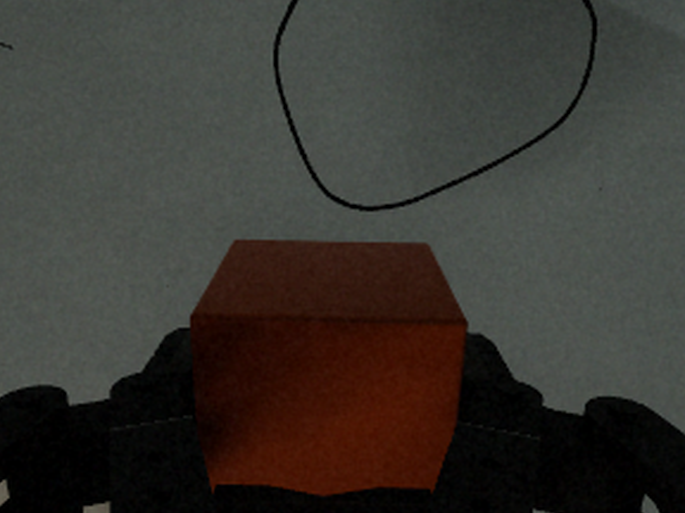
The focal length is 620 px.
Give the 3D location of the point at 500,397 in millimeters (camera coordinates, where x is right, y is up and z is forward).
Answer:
(28, -25, 109)

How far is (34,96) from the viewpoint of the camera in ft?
0.702

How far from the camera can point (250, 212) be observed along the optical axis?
22.7cm

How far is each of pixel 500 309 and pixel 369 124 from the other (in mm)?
87

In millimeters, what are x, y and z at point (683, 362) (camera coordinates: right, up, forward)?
(136, -43, 246)

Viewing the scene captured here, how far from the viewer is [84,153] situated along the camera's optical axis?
220 mm

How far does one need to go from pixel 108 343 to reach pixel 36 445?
0.150 m

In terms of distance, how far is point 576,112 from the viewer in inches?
8.55

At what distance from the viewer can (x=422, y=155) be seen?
22.1cm

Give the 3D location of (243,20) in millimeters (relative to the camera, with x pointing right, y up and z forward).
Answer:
(-33, 78, 208)

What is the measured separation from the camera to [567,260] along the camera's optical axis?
23.3 cm

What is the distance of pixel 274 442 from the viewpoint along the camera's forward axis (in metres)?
0.116

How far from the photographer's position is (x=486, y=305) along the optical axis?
238mm

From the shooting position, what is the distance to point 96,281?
0.767 ft
